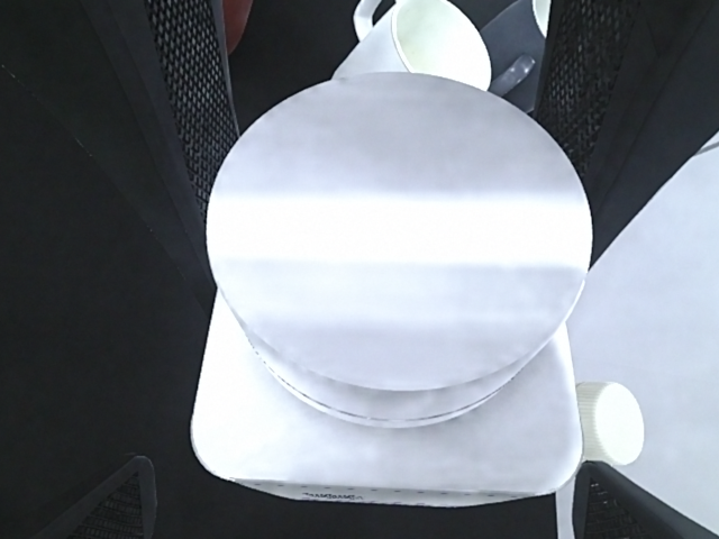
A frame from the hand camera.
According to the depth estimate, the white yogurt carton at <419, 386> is four centimetres from the camera.
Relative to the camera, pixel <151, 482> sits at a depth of eleven centimetres.
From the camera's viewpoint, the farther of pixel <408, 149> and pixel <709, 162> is pixel <709, 162>.
